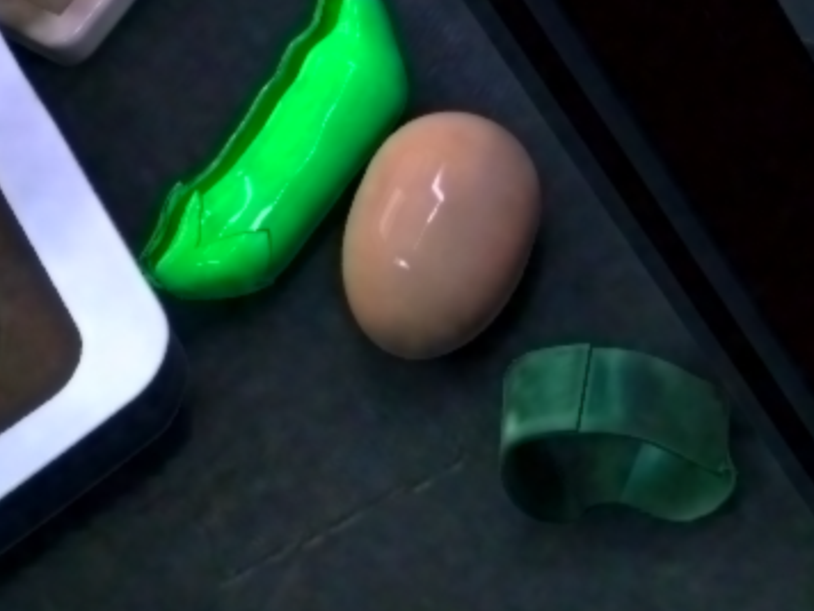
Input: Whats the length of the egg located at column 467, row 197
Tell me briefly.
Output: around 6.0 cm
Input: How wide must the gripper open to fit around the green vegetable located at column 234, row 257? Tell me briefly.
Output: Best guess: 2.5 cm.
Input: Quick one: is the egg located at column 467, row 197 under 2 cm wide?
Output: nope
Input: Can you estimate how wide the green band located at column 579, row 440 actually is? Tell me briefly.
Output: I'd say 5.1 cm.
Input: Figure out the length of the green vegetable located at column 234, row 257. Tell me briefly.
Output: That's around 8.4 cm.
